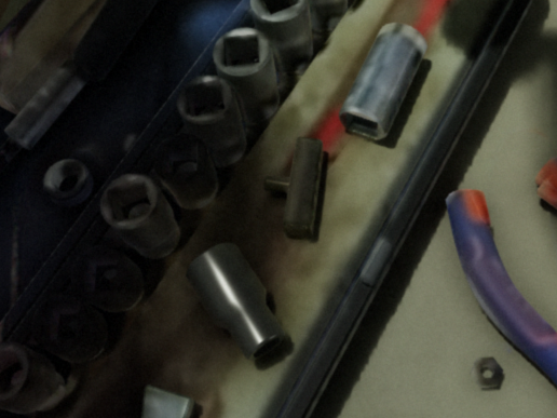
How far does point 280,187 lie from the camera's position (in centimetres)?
26.2

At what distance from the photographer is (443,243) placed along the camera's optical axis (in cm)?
27.5

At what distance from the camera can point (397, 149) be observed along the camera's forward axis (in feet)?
0.89

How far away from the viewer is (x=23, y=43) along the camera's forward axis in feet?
0.99

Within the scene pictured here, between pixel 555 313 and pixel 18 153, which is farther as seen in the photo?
pixel 18 153

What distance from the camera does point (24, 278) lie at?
0.915 ft

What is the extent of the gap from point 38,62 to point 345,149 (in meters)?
0.14

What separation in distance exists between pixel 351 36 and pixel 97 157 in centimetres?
12.3

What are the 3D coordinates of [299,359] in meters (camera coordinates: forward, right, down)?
(0.243, 0.007, 0.052)

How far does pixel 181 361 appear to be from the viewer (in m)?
0.25

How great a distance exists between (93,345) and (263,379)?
62 mm

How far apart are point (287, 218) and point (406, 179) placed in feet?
0.17

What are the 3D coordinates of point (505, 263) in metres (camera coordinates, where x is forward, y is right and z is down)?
(0.269, 0.089, 0.021)

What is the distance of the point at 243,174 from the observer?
27.4 cm

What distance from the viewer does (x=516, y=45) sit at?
30.8 centimetres

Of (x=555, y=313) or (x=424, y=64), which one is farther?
(x=424, y=64)
